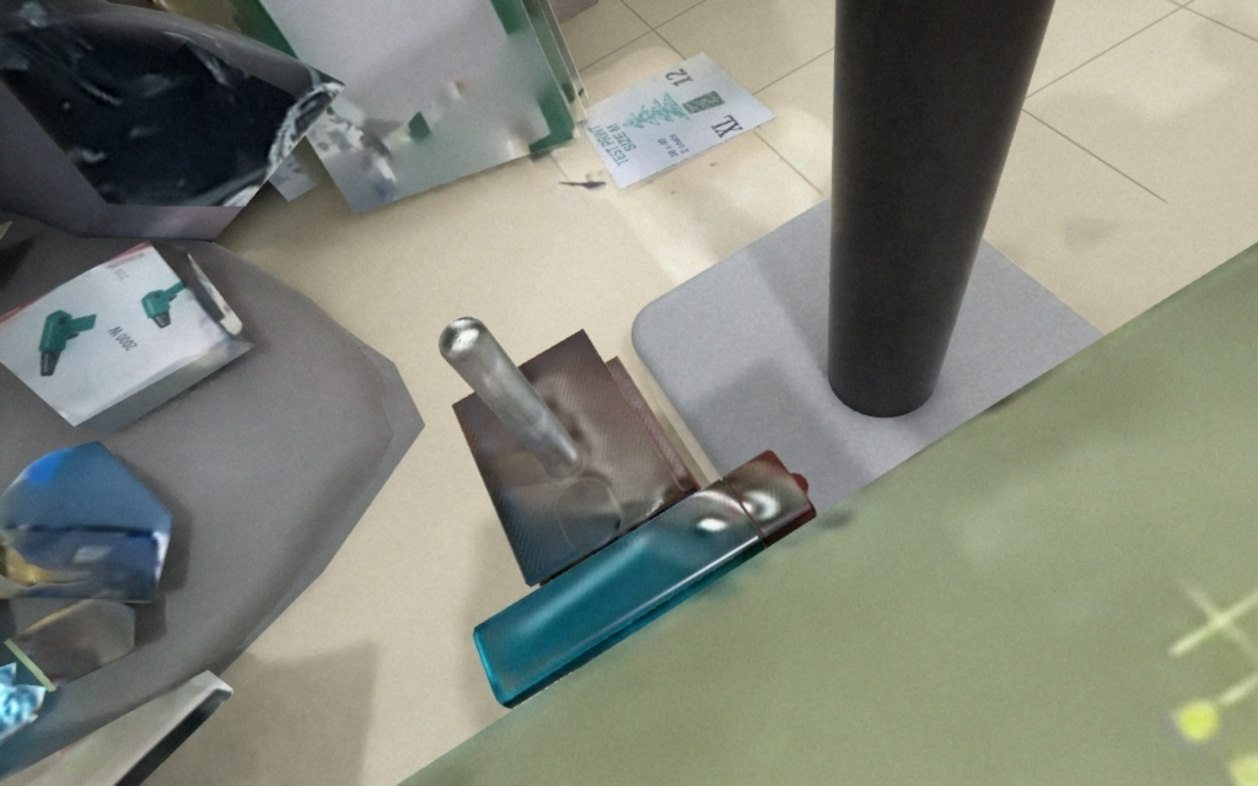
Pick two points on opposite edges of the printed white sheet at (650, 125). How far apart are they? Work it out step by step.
True size ≈ 36.2 cm
Endpoints: (597, 151), (739, 84)
Size in the image = √((739 − 597)² + (151 − 84)²) = 157 px
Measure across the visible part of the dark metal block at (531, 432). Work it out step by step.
True size ≈ 5.4 cm
Endpoints: (476, 466), (628, 374)
Size in the image = √((628 − 476)² + (466 − 374)²) = 178 px
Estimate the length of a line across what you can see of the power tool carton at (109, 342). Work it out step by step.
True size ≈ 31.5 cm
Endpoints: (32, 390), (209, 281)
Size in the image = √((209 − 32)² + (390 − 281)²) = 208 px
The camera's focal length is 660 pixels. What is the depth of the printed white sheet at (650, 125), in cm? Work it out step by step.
Depth = focal length × true size ÷ size in the image = 660 × 36.2 ÷ 157 = 152.2 cm
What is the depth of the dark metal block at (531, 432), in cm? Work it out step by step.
Depth = focal length × true size ÷ size in the image = 660 × 5.4 ÷ 178 = 20.0 cm
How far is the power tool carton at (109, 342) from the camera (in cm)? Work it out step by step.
Depth = focal length × true size ÷ size in the image = 660 × 31.5 ÷ 208 = 100.0 cm
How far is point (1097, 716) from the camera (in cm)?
12.3
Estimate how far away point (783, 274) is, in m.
0.93
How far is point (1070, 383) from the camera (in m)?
0.15
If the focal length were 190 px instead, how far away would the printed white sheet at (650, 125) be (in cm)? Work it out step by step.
Depth = focal length × true size ÷ size in the image = 190 × 36.2 ÷ 157 = 43.8 cm
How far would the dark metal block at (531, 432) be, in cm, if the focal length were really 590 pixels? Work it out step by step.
Depth = focal length × true size ÷ size in the image = 590 × 5.4 ÷ 178 = 17.9 cm
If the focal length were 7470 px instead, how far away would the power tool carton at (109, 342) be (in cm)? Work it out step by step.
Depth = focal length × true size ÷ size in the image = 7470 × 31.5 ÷ 208 = 1131.3 cm
